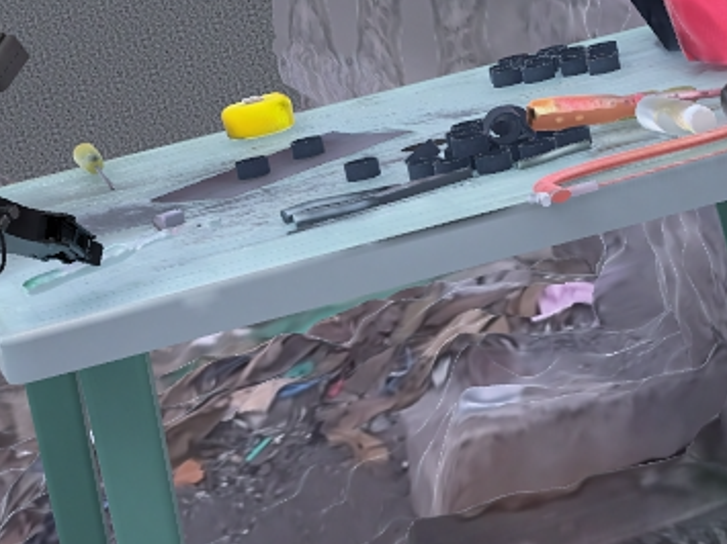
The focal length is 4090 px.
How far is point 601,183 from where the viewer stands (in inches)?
122.76

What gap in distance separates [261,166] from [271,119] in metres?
0.269

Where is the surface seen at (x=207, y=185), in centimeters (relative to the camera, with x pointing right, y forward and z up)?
(-13.7, 358.9, 7.6)

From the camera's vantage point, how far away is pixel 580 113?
3.364m

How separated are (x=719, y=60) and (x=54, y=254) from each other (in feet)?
2.355

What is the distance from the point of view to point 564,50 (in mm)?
3860

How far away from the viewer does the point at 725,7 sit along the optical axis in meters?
3.531

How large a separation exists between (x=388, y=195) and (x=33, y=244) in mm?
333

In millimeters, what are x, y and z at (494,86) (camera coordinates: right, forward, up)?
(122, 3808, 172)

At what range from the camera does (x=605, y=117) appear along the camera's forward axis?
3.369 m

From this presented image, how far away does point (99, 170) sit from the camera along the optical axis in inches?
149.13

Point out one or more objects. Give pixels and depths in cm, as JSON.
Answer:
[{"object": "yellow tape measure", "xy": [236, 121], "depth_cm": 384.0}, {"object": "sandpaper sheet", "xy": [228, 185], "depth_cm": 357.0}]

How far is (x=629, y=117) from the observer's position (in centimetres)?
341.4

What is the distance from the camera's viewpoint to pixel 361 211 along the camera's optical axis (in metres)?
3.258
